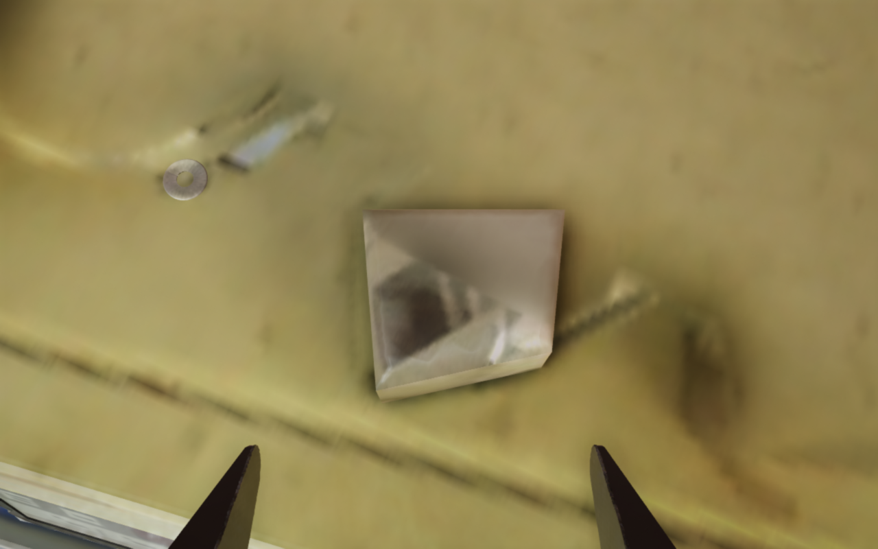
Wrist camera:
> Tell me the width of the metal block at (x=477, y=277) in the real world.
1.5 inches
